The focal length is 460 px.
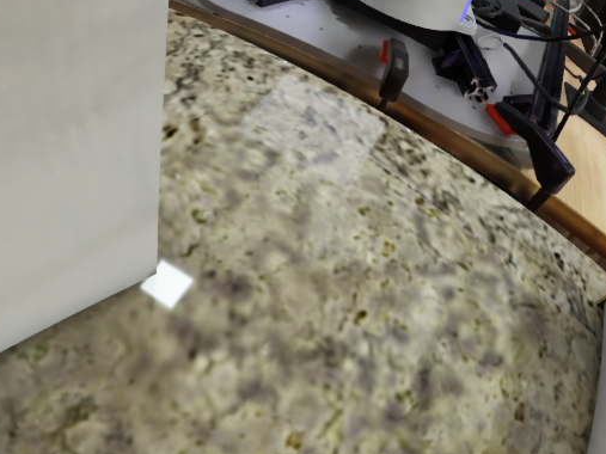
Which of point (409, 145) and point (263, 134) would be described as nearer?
point (263, 134)

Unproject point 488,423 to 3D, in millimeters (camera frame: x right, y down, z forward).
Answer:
(67, 65, 142)

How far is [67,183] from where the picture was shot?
8.5 cm

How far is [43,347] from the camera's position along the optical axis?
0.11 meters

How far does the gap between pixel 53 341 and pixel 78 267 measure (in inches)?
1.09

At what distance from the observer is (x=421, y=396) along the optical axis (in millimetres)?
141

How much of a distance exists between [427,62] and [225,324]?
1.296 ft

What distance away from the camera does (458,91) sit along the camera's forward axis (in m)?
0.43

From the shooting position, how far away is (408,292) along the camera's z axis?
0.538 ft

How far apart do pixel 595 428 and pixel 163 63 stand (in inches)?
7.55

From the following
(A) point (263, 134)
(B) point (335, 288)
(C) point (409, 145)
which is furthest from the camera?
(C) point (409, 145)

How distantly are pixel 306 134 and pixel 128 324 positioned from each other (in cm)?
11.3

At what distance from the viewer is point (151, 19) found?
7.1 centimetres

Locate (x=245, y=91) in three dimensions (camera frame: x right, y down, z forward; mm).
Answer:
(-25, -63, 206)

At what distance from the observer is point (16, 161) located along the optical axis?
7.1cm

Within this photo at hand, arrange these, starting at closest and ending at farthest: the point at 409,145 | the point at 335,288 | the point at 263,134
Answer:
1. the point at 335,288
2. the point at 263,134
3. the point at 409,145

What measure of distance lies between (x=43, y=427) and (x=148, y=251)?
58 millimetres

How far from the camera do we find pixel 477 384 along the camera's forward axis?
0.491 feet

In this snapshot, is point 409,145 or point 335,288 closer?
point 335,288

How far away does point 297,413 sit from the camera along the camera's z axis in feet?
0.41

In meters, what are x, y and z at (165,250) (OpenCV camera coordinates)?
(-0.044, 0.008, 0.145)

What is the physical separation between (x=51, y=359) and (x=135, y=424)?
0.03 m
